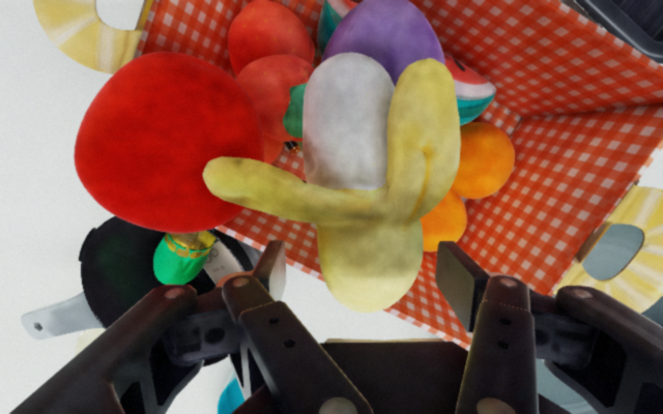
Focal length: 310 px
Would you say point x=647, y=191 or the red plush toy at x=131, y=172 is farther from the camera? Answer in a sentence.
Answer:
It would be point x=647, y=191.
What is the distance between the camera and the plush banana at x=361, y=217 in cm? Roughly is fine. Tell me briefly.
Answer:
Somewhere near 11 centimeters.
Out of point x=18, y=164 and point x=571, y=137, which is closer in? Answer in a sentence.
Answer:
Point x=571, y=137 is the nearer one.
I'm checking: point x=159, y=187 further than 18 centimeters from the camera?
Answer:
no
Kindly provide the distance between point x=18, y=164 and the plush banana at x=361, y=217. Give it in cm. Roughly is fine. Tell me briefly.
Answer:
32 centimeters or so.
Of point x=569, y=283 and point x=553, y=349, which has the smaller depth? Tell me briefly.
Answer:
Point x=553, y=349, by the look of it.
